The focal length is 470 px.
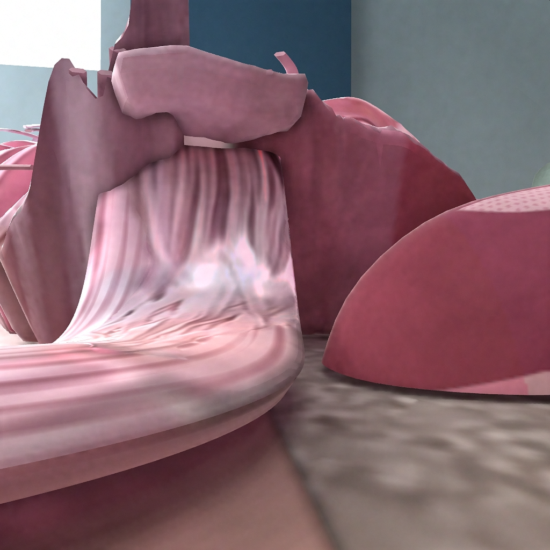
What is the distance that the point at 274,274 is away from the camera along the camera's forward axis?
7.89 inches

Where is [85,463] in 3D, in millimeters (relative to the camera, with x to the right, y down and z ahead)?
(-28, 28, 69)

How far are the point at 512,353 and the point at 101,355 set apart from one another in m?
0.129

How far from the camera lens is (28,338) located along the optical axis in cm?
28.2

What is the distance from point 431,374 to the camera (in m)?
0.161

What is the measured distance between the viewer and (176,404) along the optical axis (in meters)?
0.082

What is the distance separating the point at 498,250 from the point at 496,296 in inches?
0.76

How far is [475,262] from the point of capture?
17.1 cm

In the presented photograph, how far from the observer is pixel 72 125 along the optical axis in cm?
20.5

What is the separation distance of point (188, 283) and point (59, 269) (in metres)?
0.084

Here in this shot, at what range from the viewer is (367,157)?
9.93 inches

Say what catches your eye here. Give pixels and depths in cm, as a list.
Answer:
- pink striped band [225, 345]: 13.2 cm

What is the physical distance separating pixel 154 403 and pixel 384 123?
0.264 m

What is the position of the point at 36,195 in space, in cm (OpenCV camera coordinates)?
(-10.8, -3.6, 21.4)

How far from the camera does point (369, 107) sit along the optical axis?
298mm

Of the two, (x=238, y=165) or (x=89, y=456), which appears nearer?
(x=89, y=456)

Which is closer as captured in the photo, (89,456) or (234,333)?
(89,456)

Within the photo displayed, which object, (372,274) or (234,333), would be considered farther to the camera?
(372,274)
